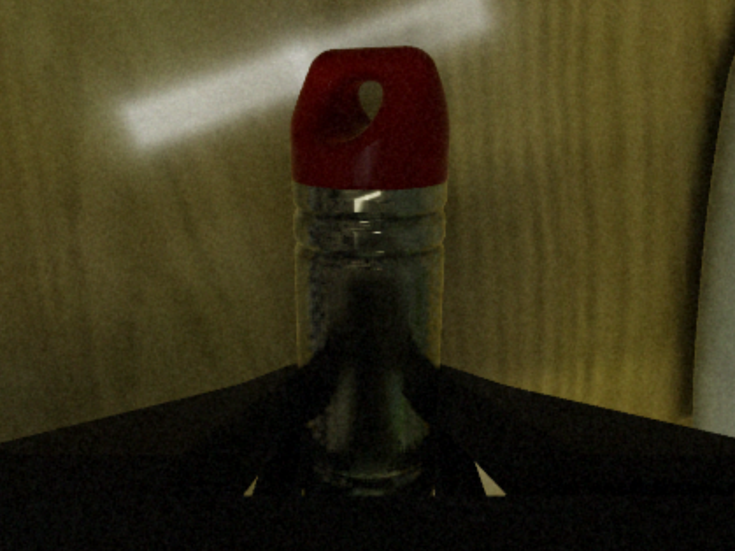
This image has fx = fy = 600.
What's the z-distance of the silver whisk near (353, 430) from the camera?
a. 10 cm
b. 15 cm
a.
What's the z-distance of the point at (418, 207) from the camera?
a. 4 cm
b. 9 cm
b.
What's the z-distance of the point at (492, 100) from the camera?
a. 8 cm
b. 4 cm
c. 16 cm
c.
What's the z-distance of the point at (146, 409) from the camera?
a. 3 cm
b. 4 cm
c. 7 cm
d. 2 cm
c.
What's the z-distance of the point at (358, 41) from the camera?
a. 15 cm
b. 30 cm
c. 58 cm
a.
